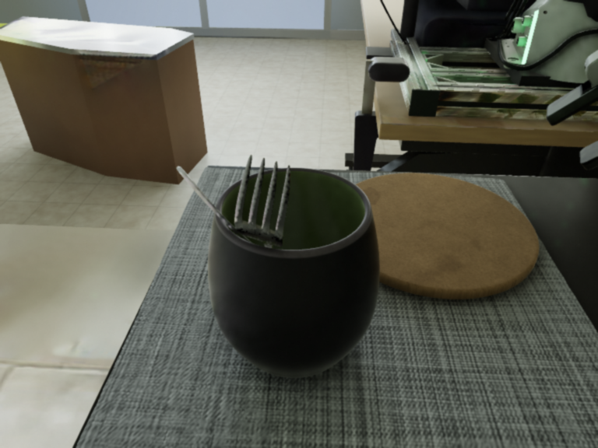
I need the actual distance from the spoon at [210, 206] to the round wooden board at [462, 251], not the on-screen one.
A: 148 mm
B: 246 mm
B
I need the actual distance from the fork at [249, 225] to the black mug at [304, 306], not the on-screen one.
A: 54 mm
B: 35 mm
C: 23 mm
A
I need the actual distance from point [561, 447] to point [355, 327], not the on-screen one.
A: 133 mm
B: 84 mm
A
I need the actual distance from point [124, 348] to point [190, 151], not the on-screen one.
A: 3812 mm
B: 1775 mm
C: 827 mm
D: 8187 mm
B
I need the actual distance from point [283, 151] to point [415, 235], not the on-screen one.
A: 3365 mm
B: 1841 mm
B
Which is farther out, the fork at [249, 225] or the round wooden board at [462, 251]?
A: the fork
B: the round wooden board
B
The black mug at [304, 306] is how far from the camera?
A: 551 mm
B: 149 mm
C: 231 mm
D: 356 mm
C
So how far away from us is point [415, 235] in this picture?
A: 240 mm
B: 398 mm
B
